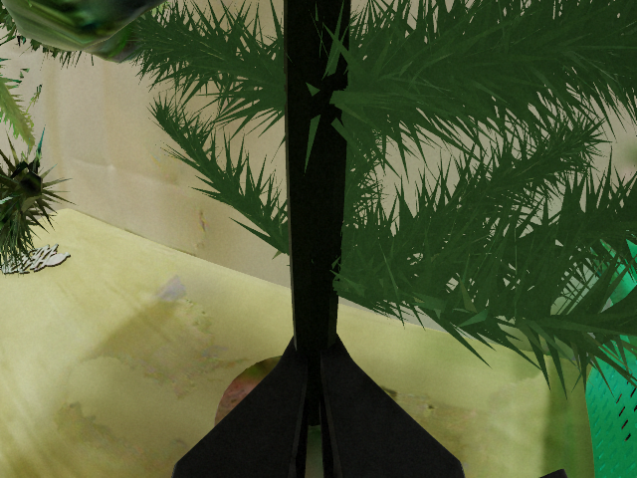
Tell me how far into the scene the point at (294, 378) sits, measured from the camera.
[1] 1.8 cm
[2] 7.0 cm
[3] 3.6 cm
2
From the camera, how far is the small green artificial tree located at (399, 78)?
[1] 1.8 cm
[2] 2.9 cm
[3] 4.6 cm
3
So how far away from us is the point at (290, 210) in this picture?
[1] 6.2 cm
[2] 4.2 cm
1
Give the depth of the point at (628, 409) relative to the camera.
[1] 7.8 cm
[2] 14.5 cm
1
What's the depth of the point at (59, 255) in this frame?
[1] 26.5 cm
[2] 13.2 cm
1
